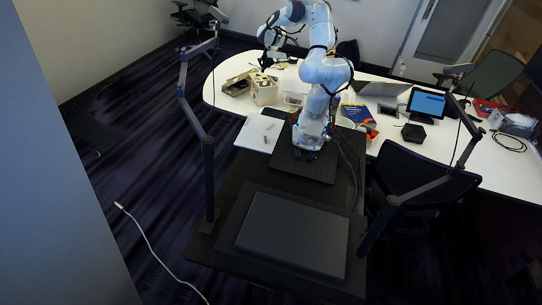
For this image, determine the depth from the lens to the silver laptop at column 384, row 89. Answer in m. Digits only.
2.19

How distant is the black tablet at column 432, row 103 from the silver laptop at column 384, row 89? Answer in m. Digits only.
0.34

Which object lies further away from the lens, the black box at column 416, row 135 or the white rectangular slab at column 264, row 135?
black box

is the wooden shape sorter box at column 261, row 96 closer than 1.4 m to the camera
No.

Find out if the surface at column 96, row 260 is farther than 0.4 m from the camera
Yes.

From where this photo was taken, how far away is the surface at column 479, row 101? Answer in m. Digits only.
2.42

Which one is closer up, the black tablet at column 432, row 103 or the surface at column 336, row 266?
surface at column 336, row 266

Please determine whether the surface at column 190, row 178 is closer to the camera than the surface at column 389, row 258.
No.

